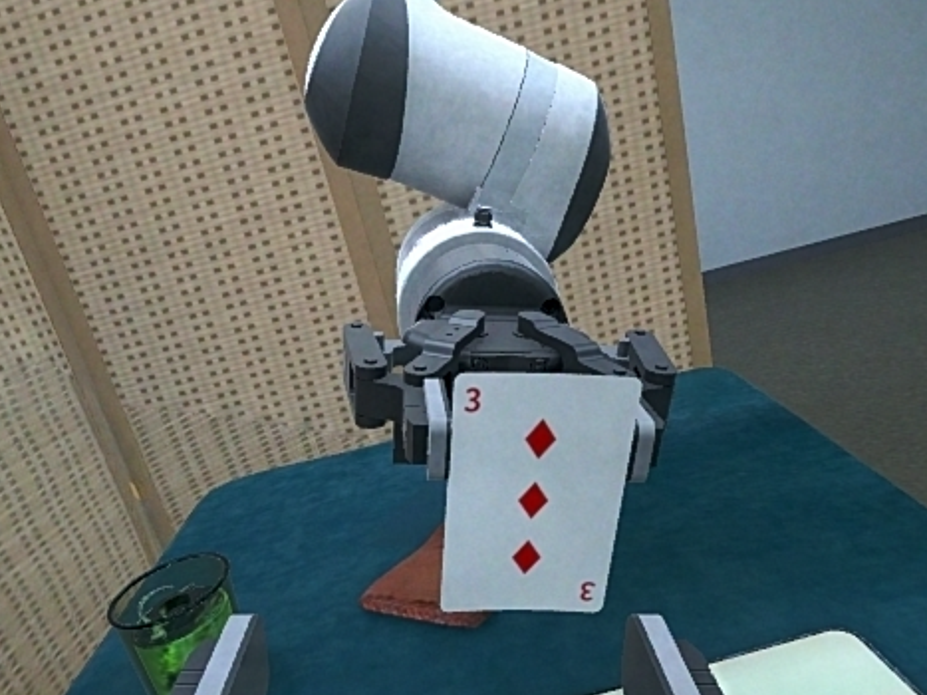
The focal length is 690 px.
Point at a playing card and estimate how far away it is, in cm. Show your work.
Pixel: (562, 483)
Edges: (446, 488), (621, 499)
Apparent size = √((621 - 446)² + (499 - 488)²) = 175 px
Physical size ≈ 5.7 cm
Distance from the camera = focal length × physical size / apparent size = 690 × 5.7 / 175 = 22.5 cm
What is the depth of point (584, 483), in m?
0.223
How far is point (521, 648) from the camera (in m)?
0.494
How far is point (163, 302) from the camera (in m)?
1.077
